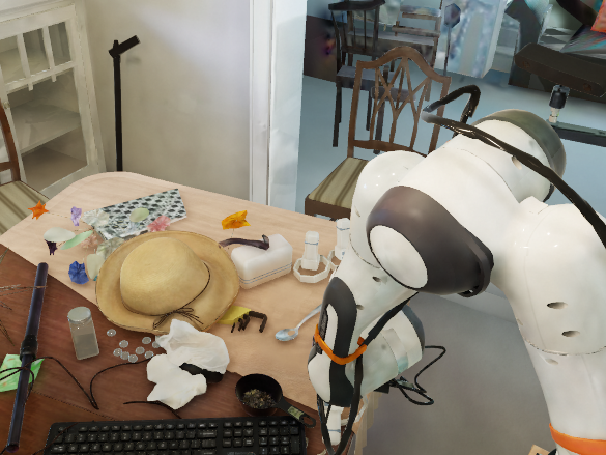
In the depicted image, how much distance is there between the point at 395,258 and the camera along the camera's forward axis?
52.6cm

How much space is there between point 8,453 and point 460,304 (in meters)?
2.01

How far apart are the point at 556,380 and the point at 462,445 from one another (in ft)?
5.36

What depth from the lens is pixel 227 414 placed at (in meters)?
1.15

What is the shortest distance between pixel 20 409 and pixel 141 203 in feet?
2.47

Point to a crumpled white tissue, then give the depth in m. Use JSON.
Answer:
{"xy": [171, 381], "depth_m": 1.179}

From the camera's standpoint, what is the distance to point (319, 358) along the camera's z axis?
844 millimetres

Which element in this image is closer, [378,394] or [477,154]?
[477,154]

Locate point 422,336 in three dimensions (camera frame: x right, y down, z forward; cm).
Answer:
(17.6, 16.1, 89.1)

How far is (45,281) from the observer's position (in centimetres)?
141.2

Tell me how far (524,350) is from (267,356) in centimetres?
151.1

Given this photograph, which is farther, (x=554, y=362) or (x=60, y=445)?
(x=60, y=445)

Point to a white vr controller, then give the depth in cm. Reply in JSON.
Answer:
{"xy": [312, 236], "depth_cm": 144.2}

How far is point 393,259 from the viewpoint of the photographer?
20.83 inches

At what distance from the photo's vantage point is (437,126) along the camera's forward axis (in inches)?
102.06

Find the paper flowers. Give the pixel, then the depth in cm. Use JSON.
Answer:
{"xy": [51, 233], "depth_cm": 140.5}

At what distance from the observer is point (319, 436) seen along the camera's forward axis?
44.13 inches

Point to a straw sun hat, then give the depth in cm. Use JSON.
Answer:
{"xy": [165, 277], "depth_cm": 127.4}

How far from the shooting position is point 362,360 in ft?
2.67

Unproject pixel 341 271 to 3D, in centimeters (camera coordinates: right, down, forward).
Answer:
(4.7, 5.4, 74.6)

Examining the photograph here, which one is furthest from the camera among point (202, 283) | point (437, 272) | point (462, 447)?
point (462, 447)
